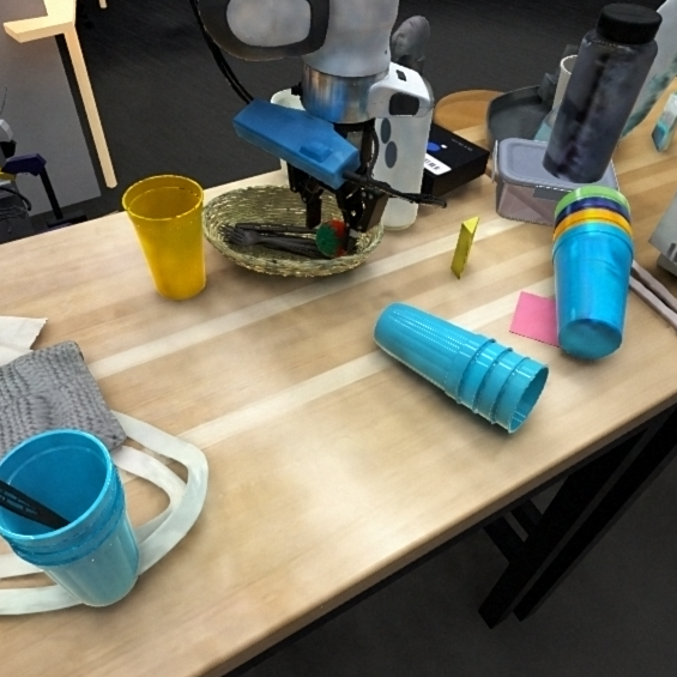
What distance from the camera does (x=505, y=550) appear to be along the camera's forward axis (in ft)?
3.920

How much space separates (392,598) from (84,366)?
3.570 feet

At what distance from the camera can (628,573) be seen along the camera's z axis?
1469 mm

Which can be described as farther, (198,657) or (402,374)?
(402,374)

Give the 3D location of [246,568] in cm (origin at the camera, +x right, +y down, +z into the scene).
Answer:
(-7.7, 19.1, 48.2)

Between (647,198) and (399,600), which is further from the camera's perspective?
(399,600)

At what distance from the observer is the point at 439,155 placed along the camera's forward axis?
0.835m

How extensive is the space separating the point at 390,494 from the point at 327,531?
68 millimetres

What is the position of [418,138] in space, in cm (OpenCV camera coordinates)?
(9.9, -24.7, 70.1)

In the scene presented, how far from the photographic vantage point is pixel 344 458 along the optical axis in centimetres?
55.6

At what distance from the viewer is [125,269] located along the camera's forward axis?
0.724 meters

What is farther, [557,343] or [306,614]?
[557,343]

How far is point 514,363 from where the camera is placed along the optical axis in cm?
54.7

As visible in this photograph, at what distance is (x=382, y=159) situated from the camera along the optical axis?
2.385 ft

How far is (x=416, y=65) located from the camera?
65.2 cm

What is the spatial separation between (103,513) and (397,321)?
0.348m

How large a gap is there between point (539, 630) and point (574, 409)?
1001mm
